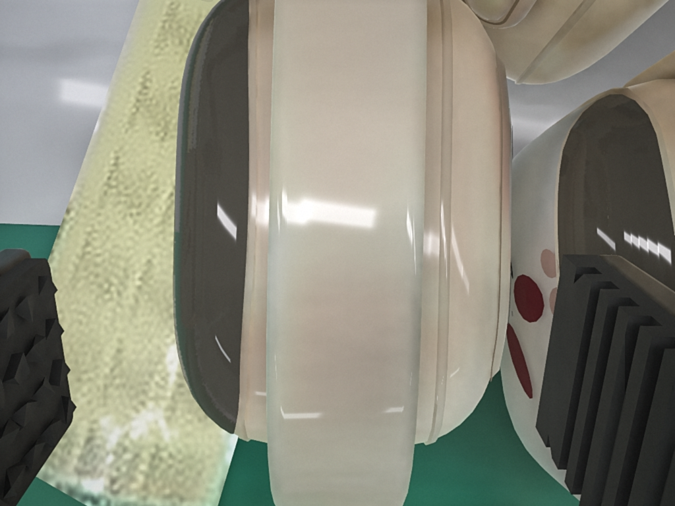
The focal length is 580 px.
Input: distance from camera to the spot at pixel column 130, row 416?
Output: Close to 0.189 m.
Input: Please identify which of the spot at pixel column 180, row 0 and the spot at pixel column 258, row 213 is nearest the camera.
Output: Closer: the spot at pixel column 258, row 213
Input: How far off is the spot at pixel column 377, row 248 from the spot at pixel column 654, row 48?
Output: Around 0.180 m, point to point.
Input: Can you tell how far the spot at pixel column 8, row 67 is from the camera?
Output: I'd estimate 0.200 m.
